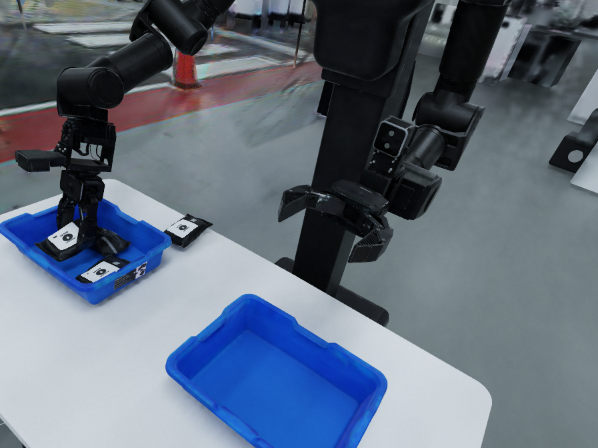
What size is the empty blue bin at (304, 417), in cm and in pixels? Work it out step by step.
Real span ~ 31.9 cm
Edges: (209, 324), (359, 442)
Span in the image = sqrt((359 - 209)**2 + (442 - 324)**2) = 191 px
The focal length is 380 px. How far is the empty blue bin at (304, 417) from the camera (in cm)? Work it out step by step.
Distance from the camera = focal length * real span / span in the image = 380 * 31.9 / 191 = 63.5 cm
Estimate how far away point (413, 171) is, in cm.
67.6
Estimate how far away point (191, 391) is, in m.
0.593
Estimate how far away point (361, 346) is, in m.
0.807
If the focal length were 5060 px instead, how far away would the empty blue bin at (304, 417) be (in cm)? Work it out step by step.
Distance from the camera = focal length * real span / span in the image = 5060 * 31.9 / 191 = 845.1 cm
